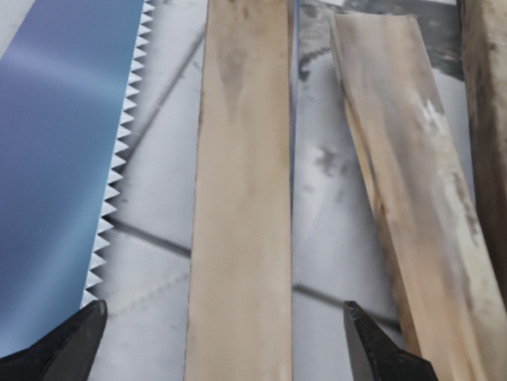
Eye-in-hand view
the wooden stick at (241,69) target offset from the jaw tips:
Right 0.00 metres / up 0.05 metres / forward 0.07 metres
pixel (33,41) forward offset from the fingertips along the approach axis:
0.15 metres
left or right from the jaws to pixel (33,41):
Left
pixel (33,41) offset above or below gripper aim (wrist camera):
Up 0.05 metres
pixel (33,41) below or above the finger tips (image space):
Above
